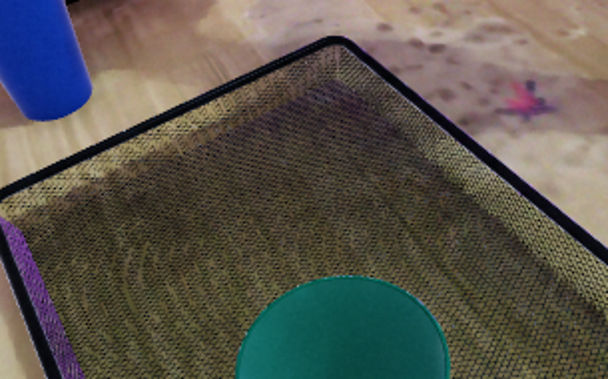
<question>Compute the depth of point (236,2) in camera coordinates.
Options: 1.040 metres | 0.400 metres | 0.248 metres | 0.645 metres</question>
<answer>0.645 metres</answer>
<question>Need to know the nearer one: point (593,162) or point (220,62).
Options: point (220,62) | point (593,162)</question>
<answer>point (593,162)</answer>
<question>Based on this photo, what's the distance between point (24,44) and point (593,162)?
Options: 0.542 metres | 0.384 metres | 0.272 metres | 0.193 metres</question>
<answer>0.384 metres</answer>
